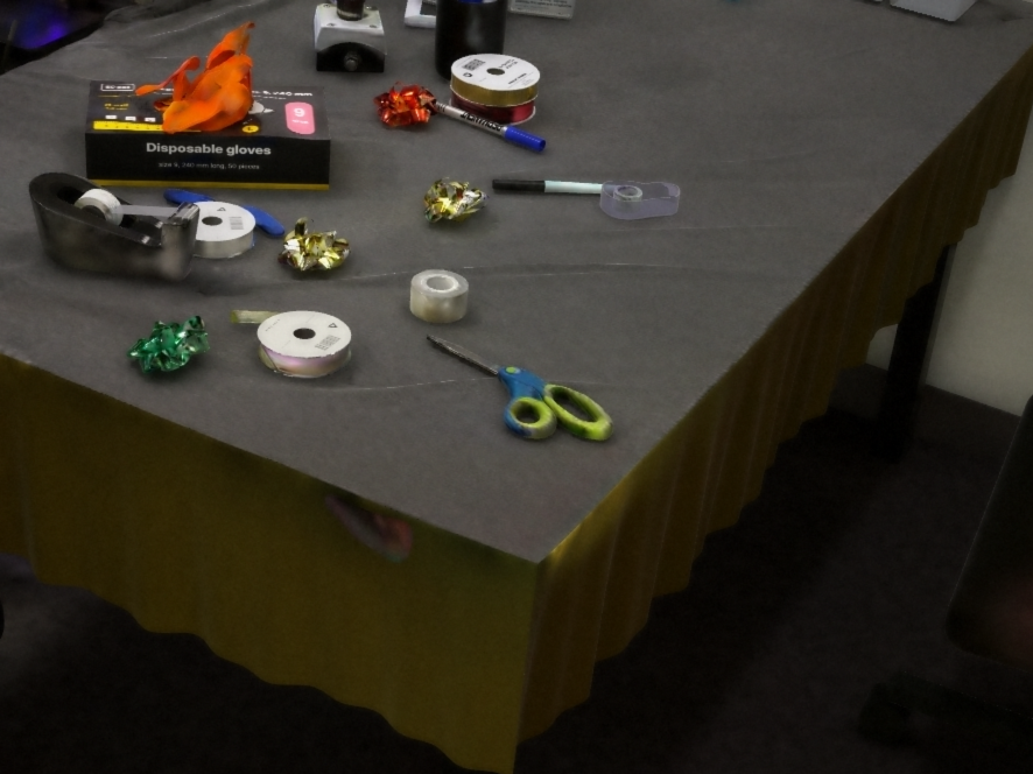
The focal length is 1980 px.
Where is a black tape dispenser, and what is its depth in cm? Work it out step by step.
Position in the image: (110, 244)
Edges: (33, 214), (195, 240)
Size in pixels = sqrt((195 - 33)^2 + (240 - 214)^2) = 164 px
Physical size ≈ 14.9 cm
Depth = focal length * physical size / size in pixels = 1980 * 14.9 / 164 = 179.9 cm
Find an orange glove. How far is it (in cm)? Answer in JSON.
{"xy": [216, 110], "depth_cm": 198.2}
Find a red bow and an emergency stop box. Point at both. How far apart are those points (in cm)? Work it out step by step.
Red bow: at (407, 105), depth ≈ 217.4 cm
Emergency stop box: at (341, 39), depth ≈ 225.6 cm
Gap across the image ≈ 12.3 cm
Depth gap = 225.6 - 217.4 = 8.2 cm
Distance = sqrt(gap across the image^2 + depth gap^2) = sqrt(12.3^2 + 8.2^2) = 14.8 cm
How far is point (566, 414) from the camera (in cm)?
170.0
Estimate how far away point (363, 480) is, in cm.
160.8
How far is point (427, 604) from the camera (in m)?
1.621
